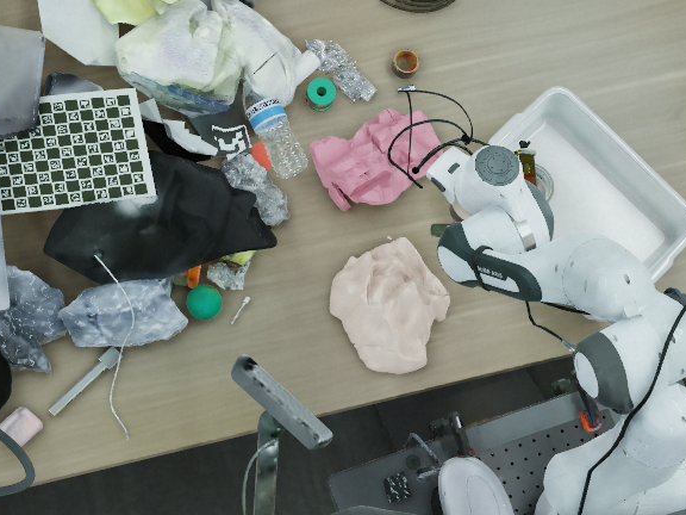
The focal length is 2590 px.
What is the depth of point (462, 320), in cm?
440.1
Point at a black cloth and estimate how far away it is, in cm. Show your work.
Position in the image: (133, 244)
Edge pixels: (44, 246), (243, 189)
Span in the image = √((243 − 44)² + (246 − 189)²) = 207 px
True span ≈ 35.0 cm
Distance from the camera = focal length × true span / span in the image = 2590 × 35.0 / 207 = 437.9 cm
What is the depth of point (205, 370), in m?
4.325
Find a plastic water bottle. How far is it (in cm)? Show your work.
Position in the image: (279, 136)
Edge pixels: (250, 83), (295, 173)
Span in the image = √((295 − 250)² + (173 − 83)²) = 101 px
True span ≈ 17.2 cm
Distance from the camera = focal length × true span / span in the image = 2590 × 17.2 / 101 = 441.1 cm
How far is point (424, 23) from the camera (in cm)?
453.3
